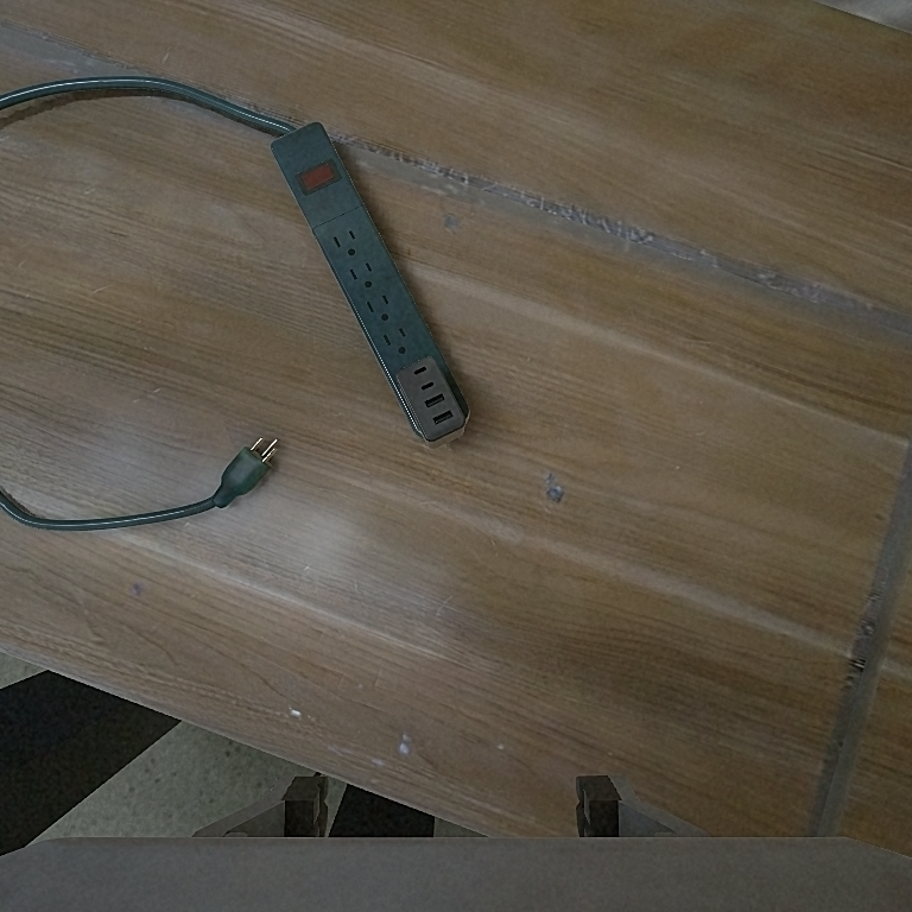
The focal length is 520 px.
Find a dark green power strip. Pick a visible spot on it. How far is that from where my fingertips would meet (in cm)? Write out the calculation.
Where the fingertips would meet: pixel (452, 797), depth ≈ 16.7 cm
Dark green power strip: pixel (327, 191), depth ≈ 40.1 cm
Ahead = object depth - fingertip depth = 40.1 - 16.7 = 23.4 cm
Right of the fingertips ≈ -9.7 cm
Down from the fingertips ≈ -31.1 cm
Total distance = sqrt(ahead^2 + right^2 + down^2) = sqrt(23.4^2 + (-9.7)^2 + (-31.1)^2) = 40.1 cm
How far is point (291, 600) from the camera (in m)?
0.405
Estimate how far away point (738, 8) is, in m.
0.458
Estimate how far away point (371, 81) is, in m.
0.447
